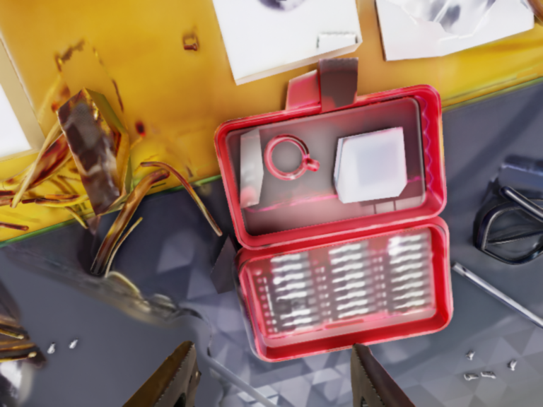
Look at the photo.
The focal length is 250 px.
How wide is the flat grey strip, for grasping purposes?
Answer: 0.017 m
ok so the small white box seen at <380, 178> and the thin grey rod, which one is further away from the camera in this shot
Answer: The thin grey rod
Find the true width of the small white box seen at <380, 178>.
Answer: 0.051 m
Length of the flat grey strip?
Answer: 0.056 m
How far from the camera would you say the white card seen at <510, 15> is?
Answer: 0.180 m
